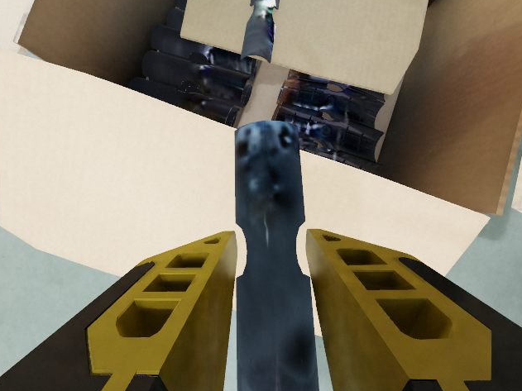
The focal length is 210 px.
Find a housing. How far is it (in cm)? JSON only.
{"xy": [289, 346], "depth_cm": 7.9}
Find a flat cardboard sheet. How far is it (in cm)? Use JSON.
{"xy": [352, 30], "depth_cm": 23.6}
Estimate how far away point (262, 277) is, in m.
0.085
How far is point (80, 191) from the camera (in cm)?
14.9
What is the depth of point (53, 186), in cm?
15.0
